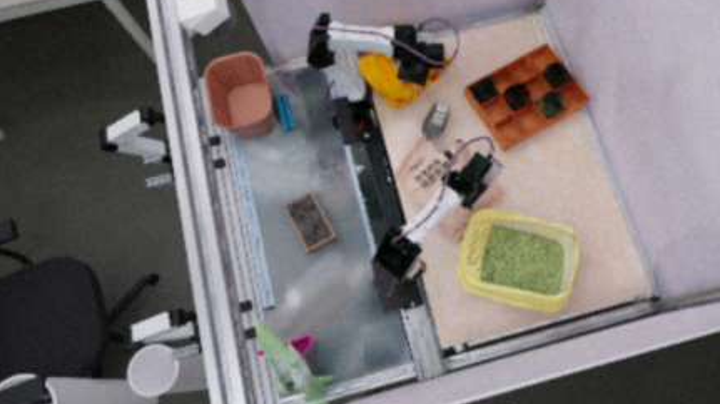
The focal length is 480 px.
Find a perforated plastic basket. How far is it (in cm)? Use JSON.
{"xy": [226, 97], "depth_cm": 175.4}
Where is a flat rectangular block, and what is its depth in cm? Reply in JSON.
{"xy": [299, 211], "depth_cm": 162.3}
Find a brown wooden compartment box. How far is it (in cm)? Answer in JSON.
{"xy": [530, 69], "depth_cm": 176.4}
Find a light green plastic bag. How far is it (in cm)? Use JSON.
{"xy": [291, 359], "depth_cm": 129.3}
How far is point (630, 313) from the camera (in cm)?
159.5
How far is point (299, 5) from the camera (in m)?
1.581
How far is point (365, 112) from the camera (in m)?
1.664
